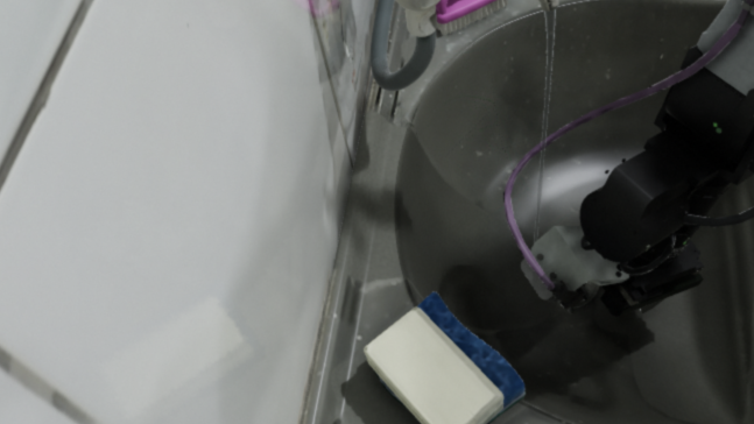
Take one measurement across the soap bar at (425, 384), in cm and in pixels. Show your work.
True span ≈ 5.4 cm
Opposite edges: (404, 404), (462, 351)
Span in pixels = √((462 − 404)² + (404 − 351)²) = 79 px
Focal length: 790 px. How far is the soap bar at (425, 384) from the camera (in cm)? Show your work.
Depth = focal length × true span ÷ span in pixels = 790 × 5.4 ÷ 79 = 54.0 cm
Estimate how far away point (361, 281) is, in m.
0.626
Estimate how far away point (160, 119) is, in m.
0.319
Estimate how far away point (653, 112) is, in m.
0.873
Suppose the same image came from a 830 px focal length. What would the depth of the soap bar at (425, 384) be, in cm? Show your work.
Depth = focal length × true span ÷ span in pixels = 830 × 5.4 ÷ 79 = 56.7 cm
